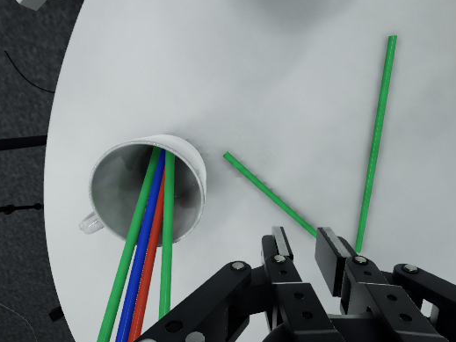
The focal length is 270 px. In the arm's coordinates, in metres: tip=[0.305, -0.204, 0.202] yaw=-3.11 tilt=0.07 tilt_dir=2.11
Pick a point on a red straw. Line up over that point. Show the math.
Red straw: pixel (153, 241)
Going straight down, the gripper lands at: (266, 171)
Error right in the picture ≈ -0.106 m
Error up in the picture ≈ -0.034 m
Picture right, in the arm's axes = (cos(yaw), sin(yaw)) = (cos(-3.11), sin(-3.11)) = (-1.000, -0.032)
Picture up, in the arm's axes = (-sin(yaw), cos(yaw)) = (0.032, -1.000)
Move = error right · picture right + error up · picture up = -0.106 · (-1.000, -0.032) + (-0.034) · (0.032, -1.000) = (0.105, 0.037) m
Target = tip + move = (0.305, -0.204) + (0.105, 0.037) = (0.410, -0.167) m
Length of the move = √(0.105² + 0.037²) = 0.111 m
Lined up already (within 0.02 m)? 0.111 ≥ 0.02, so no
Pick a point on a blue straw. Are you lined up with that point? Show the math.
Blue straw: pixel (147, 221)
Going straight down, the gripper lands at: (266, 171)
Error right in the picture ≈ -0.114 m
Error up in the picture ≈ -0.021 m
Picture right, in the arm's axes = (cos(yaw), sin(yaw)) = (cos(-3.11), sin(-3.11)) = (-1.000, -0.032)
Picture up, in the arm's axes = (-sin(yaw), cos(yaw)) = (0.032, -1.000)
Move = error right · picture right + error up · picture up = -0.114 · (-1.000, -0.032) + (-0.021) · (0.032, -1.000) = (0.113, 0.025) m
Target = tip + move = (0.305, -0.204) + (0.113, 0.025) = (0.418, -0.179) m
Length of the move = √(0.113² + 0.025²) = 0.116 m
Lined up (within 0.02 m)? 0.116 ≥ 0.02, so no
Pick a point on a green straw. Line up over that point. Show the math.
Green straw: pixel (359, 236)
Going straight down, the gripper lands at: (266, 171)
Error right in the picture ≈ 0.121 m
Error up in the picture ≈ -0.081 m
Picture right, in the arm's axes = (cos(yaw), sin(yaw)) = (cos(-3.11), sin(-3.11)) = (-1.000, -0.032)
Picture up, in the arm's axes = (-sin(yaw), cos(yaw)) = (0.032, -1.000)
Move = error right · picture right + error up · picture up = 0.121 · (-1.000, -0.032) + (-0.081) · (0.032, -1.000) = (-0.124, 0.077) m
Target = tip + move = (0.305, -0.204) + (-0.124, 0.077) = (0.181, -0.127) m
Length of the move = √((-0.124)² + 0.077²) = 0.146 m
Lined up already (within 0.02 m)? 0.146 ≥ 0.02, so no
